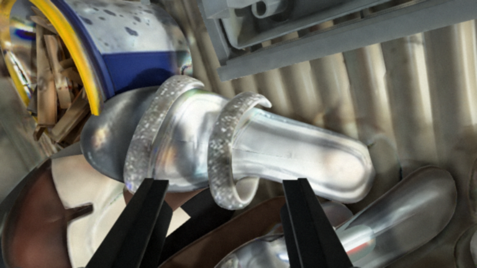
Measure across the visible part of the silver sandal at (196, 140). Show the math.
Real span ≈ 23.8 cm
Endpoints: (86, 122), (374, 169)
Span in pixels = √((374 − 86)² + (169 − 122)²) = 292 px
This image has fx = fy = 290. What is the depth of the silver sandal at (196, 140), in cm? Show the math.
Distance from the camera = focal length × real span ÷ span in pixels = 290 × 23.8 ÷ 292 = 23.6 cm
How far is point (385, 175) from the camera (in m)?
0.24
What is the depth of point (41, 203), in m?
0.22
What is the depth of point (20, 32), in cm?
26.3
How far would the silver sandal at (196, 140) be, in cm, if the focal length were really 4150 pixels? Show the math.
Distance from the camera = focal length × real span ÷ span in pixels = 4150 × 23.8 ÷ 292 = 338.3 cm
